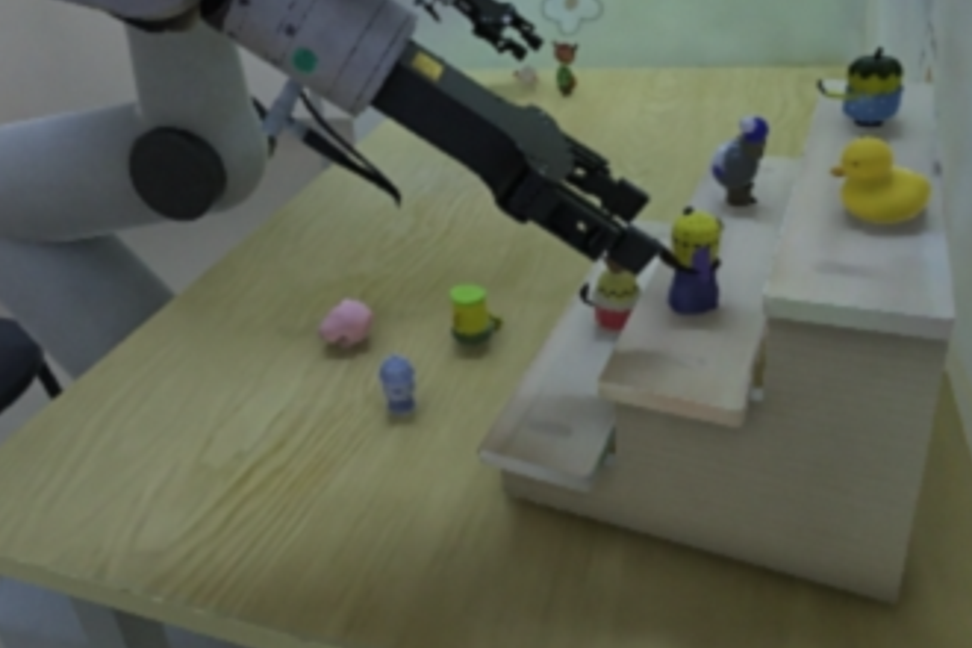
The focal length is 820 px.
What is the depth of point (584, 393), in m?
0.467
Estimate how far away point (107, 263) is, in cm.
103.0
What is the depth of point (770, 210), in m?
0.512
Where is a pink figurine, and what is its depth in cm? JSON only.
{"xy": [354, 319], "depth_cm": 61.8}
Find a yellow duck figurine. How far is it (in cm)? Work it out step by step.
Pixel: (867, 178)
Opposite edges: (842, 154), (912, 217)
Size in the image = √((912 - 842)² + (217 - 154)²) = 94 px
Real size ≈ 3.9 cm
Distance from the camera = focal length × real size / size in the image = 820 × 3.9 / 94 = 34.0 cm
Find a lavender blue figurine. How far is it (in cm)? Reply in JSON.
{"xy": [393, 387], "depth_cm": 54.0}
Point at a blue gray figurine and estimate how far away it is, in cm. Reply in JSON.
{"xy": [743, 148], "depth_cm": 50.4}
